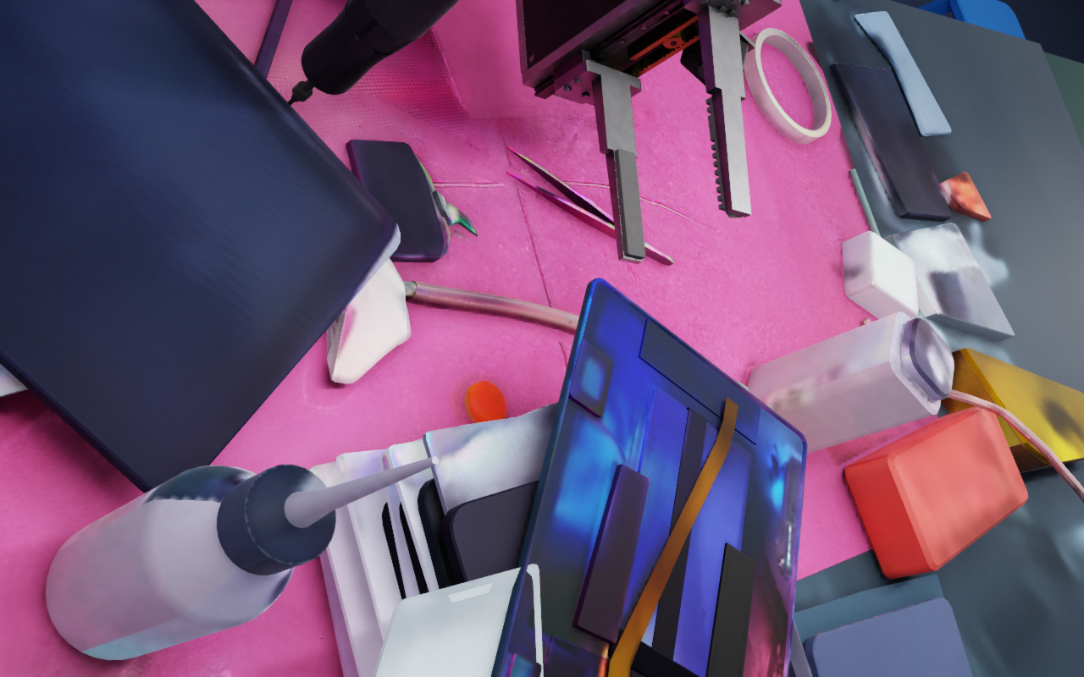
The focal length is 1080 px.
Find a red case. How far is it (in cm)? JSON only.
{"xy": [913, 527], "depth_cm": 69.1}
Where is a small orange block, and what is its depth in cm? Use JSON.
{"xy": [954, 190], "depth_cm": 98.5}
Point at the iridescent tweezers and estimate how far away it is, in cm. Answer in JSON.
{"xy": [585, 206], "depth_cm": 62.9}
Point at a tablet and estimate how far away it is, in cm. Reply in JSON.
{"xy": [646, 443], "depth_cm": 47.6}
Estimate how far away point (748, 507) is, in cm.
51.3
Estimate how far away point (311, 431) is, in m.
0.462
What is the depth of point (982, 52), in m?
1.185
